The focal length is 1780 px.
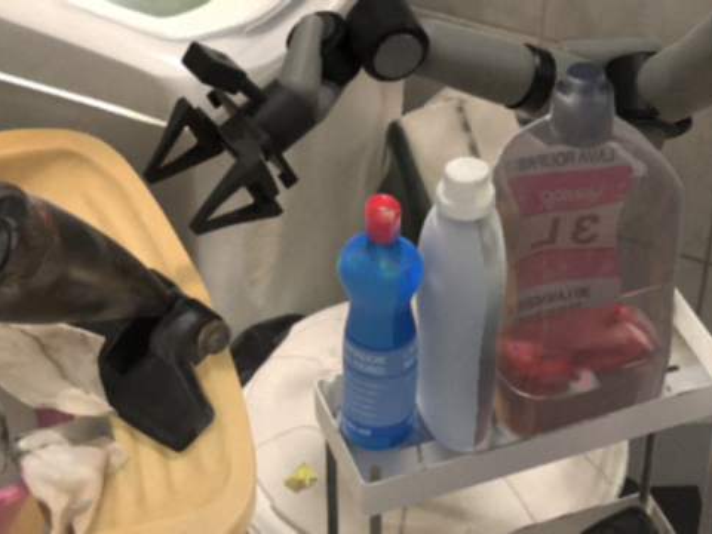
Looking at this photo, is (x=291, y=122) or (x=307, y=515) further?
(x=307, y=515)

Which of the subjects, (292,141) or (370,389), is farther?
(292,141)

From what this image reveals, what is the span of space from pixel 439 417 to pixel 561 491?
44.2 centimetres

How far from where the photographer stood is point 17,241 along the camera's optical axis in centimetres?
147.3

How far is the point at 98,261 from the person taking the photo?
1.520 meters

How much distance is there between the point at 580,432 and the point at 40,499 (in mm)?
454

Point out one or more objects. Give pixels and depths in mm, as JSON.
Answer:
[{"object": "blue bottle", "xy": [387, 356], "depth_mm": 1411}, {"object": "white softener bottle", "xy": [450, 285], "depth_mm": 1370}, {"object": "dark vacuum dust cup", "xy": [155, 384], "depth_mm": 1590}]

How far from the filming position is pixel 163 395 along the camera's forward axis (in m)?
1.579

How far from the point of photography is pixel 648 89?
5.457ft

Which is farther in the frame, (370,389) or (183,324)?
(183,324)

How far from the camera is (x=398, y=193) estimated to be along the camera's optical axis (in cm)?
230.3

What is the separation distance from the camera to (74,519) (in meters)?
1.530

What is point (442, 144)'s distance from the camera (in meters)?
2.310

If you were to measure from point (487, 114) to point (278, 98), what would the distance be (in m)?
0.776

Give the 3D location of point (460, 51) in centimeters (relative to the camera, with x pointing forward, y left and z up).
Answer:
(160.8, -9.5, 19.5)

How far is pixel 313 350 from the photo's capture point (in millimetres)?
2017

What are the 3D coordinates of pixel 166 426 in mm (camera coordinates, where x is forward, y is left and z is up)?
(1559, 165, -139)

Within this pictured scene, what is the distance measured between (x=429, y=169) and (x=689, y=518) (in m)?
0.559
